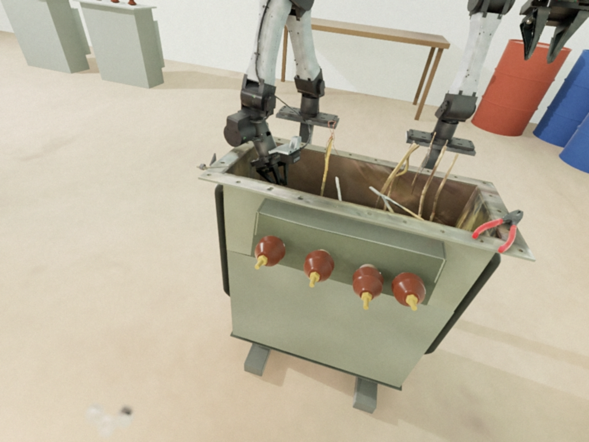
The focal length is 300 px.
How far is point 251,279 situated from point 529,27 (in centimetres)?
89.6

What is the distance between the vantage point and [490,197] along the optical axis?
2.607 feet

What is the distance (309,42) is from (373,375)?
3.653 ft

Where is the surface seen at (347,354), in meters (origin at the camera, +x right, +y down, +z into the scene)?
(0.186, 0.473, 1.064)

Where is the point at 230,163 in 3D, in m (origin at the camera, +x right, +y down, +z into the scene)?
(-0.168, -0.151, 0.786)

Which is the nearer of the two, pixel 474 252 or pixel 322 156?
pixel 474 252

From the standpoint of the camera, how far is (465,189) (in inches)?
34.06

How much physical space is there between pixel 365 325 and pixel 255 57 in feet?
2.648

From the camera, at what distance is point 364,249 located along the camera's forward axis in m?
0.674

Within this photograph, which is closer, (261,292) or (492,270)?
(492,270)

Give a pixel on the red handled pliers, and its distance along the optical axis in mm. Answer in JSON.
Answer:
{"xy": [515, 220], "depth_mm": 687}

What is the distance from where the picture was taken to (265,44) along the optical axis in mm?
689

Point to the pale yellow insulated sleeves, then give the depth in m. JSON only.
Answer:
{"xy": [412, 147], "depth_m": 0.802}

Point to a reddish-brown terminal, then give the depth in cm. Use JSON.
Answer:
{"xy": [414, 289], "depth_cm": 60.9}

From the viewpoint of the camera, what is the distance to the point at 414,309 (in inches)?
22.61

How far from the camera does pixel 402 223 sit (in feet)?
2.120

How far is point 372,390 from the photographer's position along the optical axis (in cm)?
108.7

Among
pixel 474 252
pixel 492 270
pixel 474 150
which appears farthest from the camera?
pixel 474 150

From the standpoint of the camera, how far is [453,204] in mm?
901

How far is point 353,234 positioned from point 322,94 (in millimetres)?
534
